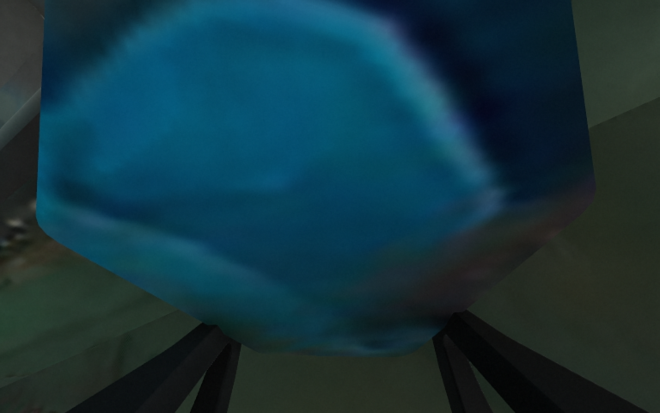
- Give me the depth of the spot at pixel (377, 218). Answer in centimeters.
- 5.8 cm.
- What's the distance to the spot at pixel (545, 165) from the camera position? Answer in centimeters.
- 5.0 cm.
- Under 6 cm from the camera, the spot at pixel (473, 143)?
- Yes.
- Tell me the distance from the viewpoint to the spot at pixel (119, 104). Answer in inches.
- 1.6 in.
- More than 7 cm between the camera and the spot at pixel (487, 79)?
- No.
